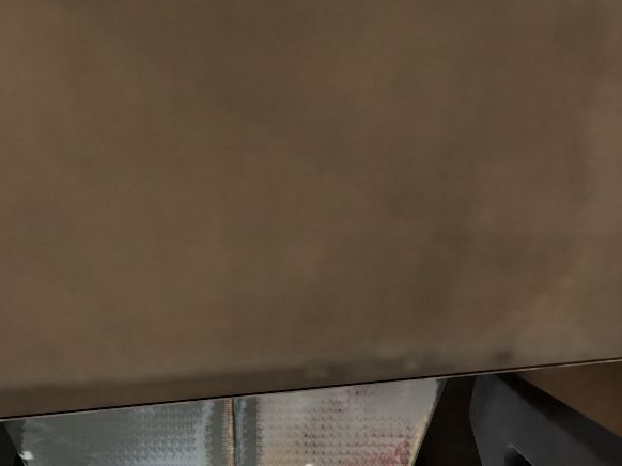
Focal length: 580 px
<question>Gripper frame: point (434, 431)'s up/down offset from the tool axis? Tell me briefly.</question>
<answer>Nudge it 32 millimeters down.</answer>
<question>do i go right to grab point (434, 431)?</question>
<answer>Yep</answer>
<question>Point (577, 402) is on the left or the right of the end effector? Tell me briefly.</question>
<answer>Going by the photo, right.</answer>
